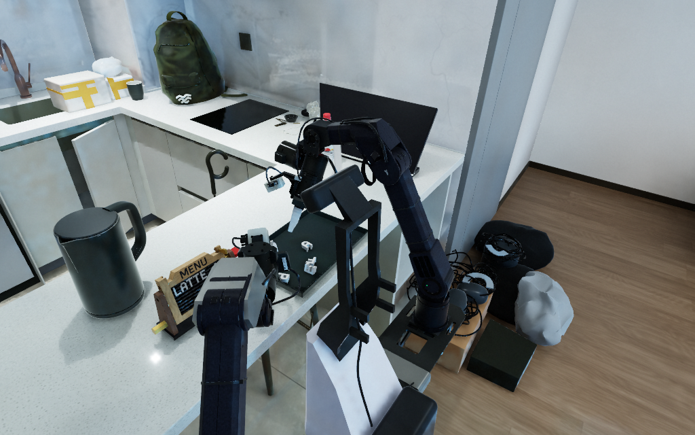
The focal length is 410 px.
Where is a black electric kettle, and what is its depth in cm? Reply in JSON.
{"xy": [89, 262], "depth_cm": 88.9}
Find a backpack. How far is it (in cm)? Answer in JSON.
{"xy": [189, 75], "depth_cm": 220.6}
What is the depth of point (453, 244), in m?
2.150
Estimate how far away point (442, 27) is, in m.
1.669
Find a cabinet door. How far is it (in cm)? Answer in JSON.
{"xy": [151, 136], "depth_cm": 222.6}
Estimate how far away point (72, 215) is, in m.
0.920
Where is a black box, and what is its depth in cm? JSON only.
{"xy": [503, 352], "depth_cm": 182.3}
